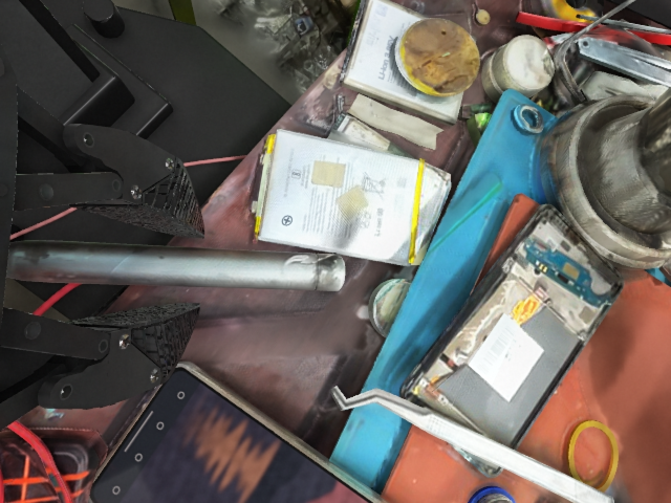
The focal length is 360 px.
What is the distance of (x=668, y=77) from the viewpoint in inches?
9.27

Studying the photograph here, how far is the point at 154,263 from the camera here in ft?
0.60

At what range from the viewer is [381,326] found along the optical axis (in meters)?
0.22

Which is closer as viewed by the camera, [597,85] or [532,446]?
[532,446]

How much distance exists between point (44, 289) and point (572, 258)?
77.5 cm

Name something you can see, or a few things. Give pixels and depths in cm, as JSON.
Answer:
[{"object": "silver cylindrical rod", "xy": [168, 270], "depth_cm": 18.4}, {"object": "opened phone", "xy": [561, 297], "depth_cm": 20.5}, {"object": "white flat battery", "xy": [344, 187], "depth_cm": 21.4}, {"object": "round metal stand", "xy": [588, 191], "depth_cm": 20.9}, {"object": "white tweezers", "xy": [570, 491], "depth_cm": 18.7}, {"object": "brown flux tin", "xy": [446, 55], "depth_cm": 23.1}]

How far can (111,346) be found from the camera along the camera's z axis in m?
0.11

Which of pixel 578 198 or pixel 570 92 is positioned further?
pixel 570 92

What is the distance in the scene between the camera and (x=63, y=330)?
0.10 metres

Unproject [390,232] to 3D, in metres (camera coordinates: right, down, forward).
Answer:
(0.034, -0.012, 0.218)

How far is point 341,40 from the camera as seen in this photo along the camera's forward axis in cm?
105.1

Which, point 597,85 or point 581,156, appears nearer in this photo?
point 581,156

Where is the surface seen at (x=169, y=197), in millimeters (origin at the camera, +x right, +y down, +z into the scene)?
(-68, -22, 145)

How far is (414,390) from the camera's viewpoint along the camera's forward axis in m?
0.18

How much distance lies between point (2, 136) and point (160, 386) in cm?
15.9

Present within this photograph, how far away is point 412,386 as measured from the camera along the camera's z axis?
18.3 centimetres

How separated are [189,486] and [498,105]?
28.1cm

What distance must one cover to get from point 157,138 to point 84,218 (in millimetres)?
196
